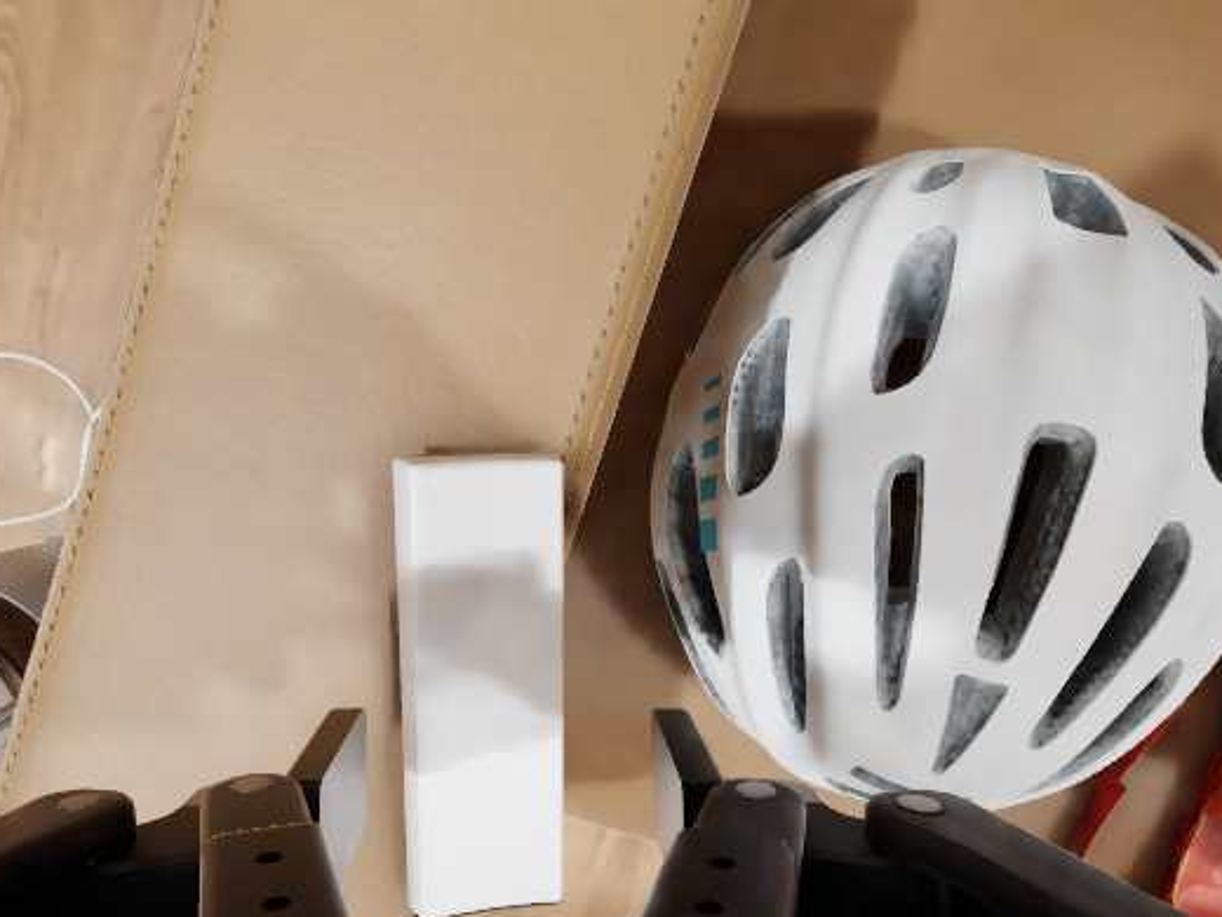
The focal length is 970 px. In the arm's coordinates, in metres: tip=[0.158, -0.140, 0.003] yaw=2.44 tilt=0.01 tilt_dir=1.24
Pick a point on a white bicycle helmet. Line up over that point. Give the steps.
White bicycle helmet: at (1049, 255)
Where the gripper would land: (512, 727)
Error right in the picture ~ 0.163 m
Error up in the picture ~ 0.109 m
Picture right, in the arm's axes = (cos(yaw), sin(yaw)) = (cos(2.44), sin(2.44)) = (-0.764, 0.645)
Picture up, in the arm's axes = (-sin(yaw), cos(yaw)) = (-0.645, -0.764)
Move = error right * picture right + error up * picture up = 0.163 * (-0.764, 0.645) + 0.109 * (-0.645, -0.764) = (-0.195, 0.022) m
New position = tip + move = (0.158, -0.140) + (-0.195, 0.022) = (-0.037, -0.118) m
Distance to move = sqrt((-0.195)**2 + 0.022**2) = 0.196 m
Lined up already (within 0.02 m)? 0.196 >= 0.02, so no
